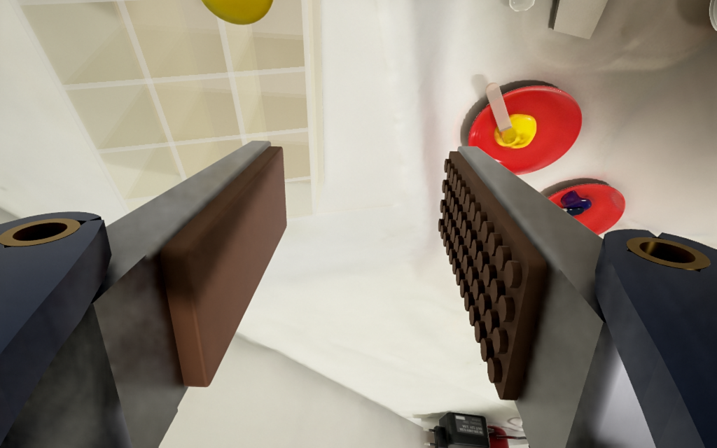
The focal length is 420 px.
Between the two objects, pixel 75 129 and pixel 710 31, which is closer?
pixel 710 31

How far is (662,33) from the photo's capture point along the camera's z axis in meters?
0.201

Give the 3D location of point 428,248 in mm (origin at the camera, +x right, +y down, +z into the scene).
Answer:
(54, 19, 322)

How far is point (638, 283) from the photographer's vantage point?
1.22 inches

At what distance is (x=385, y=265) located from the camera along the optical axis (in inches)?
13.83

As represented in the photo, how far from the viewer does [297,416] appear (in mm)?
481

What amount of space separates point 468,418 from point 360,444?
0.570 ft

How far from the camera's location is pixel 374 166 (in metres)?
0.237

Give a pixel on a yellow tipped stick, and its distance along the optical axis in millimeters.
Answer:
[492,89], 215 millimeters

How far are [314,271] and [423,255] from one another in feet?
0.314

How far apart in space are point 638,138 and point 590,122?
3.4 centimetres

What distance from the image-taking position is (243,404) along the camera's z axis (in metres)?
0.428

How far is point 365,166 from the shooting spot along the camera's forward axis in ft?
0.779

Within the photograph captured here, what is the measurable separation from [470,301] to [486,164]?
0.089ft

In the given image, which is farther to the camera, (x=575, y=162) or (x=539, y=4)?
(x=575, y=162)

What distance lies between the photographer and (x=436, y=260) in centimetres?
34.4

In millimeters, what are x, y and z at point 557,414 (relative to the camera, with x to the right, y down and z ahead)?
(20, 19, 42)

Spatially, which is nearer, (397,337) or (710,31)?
(710,31)
